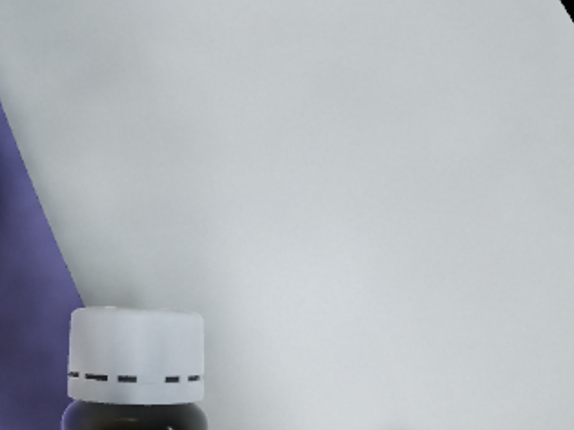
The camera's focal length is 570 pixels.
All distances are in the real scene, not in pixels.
* **point 343,367 to point 106,343 straight line:** 0.082m.
* **point 214,339 camera range:** 0.140m.
* **depth reading for point 59,19:** 0.153m.
* **sensor-to-point 343,367 distance:** 0.143m.
* **range to point 106,343:** 0.076m.
